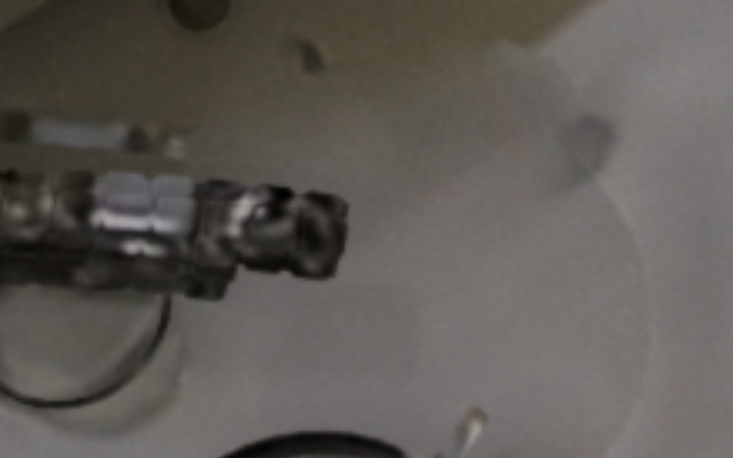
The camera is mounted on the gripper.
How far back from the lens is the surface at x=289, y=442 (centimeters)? approx. 13.0 centimeters
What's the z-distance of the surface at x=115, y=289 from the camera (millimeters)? approx. 138 millimeters
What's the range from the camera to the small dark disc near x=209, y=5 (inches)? approx. 5.8 inches
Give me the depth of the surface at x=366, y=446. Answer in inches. approx. 5.1 inches
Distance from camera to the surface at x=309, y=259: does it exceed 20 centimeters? no
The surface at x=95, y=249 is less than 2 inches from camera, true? no
